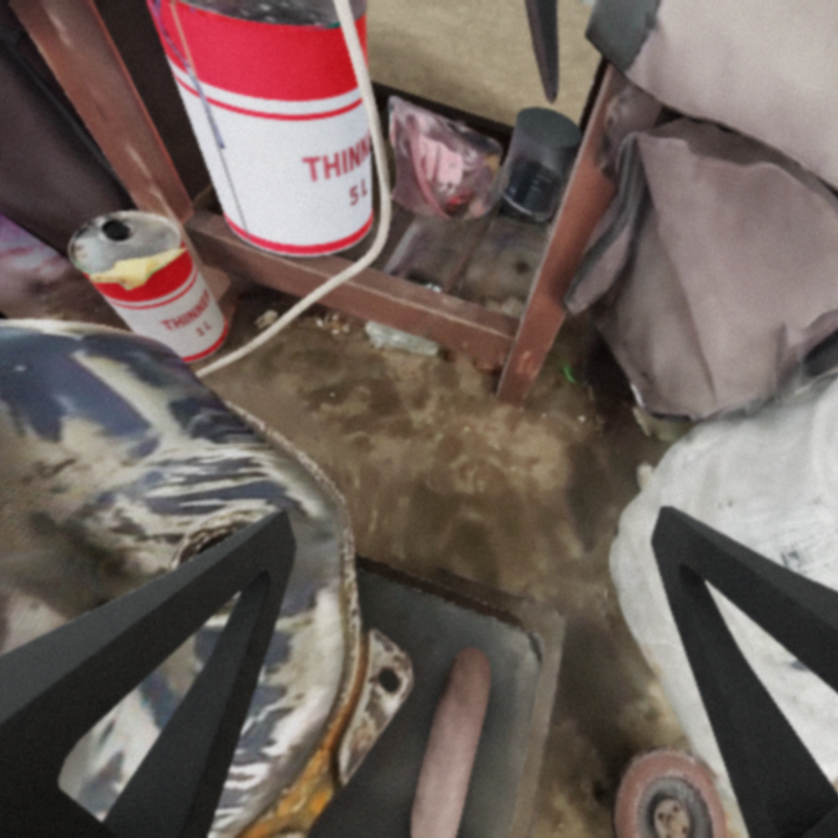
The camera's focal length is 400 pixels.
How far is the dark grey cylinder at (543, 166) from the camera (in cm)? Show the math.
Physical span ≈ 9.5 cm
Edge pixels: (506, 157), (567, 172)
Span in the image = √((567 - 506)² + (172 - 157)²) = 63 px
Depth = focal length · physical span / span in the image = 400 · 9.5 / 63 = 60.3 cm
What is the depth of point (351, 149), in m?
0.469
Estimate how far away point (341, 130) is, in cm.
44.2
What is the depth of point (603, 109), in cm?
29.5
